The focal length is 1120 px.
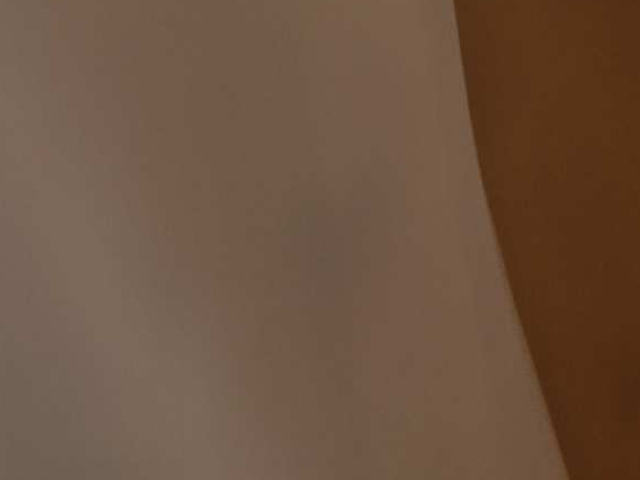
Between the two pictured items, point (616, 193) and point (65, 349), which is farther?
point (616, 193)

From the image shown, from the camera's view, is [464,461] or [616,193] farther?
[616,193]

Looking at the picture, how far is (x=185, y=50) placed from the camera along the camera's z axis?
0.061 metres

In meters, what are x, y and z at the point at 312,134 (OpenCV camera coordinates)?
(0.000, -0.006, 0.063)

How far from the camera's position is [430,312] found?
66 millimetres

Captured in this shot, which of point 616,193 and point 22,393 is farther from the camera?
point 616,193

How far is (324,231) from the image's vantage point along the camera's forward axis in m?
0.063

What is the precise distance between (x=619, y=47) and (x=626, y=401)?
37 millimetres

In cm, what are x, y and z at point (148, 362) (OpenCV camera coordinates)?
(-0.9, 0.6, 5.9)

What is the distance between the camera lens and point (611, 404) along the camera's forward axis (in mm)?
116

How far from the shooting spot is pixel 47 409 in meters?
0.058

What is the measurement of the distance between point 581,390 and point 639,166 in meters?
0.024

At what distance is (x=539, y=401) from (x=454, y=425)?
0.020m

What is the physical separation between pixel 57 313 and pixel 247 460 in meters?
0.013

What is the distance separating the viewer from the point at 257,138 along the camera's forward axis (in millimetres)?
62

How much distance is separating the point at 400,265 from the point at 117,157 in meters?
0.017

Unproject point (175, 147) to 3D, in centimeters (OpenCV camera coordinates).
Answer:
(-0.8, -0.5, 6.1)

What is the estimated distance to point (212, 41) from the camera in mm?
62

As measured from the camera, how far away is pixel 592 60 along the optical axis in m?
0.114

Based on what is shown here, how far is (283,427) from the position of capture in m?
0.061
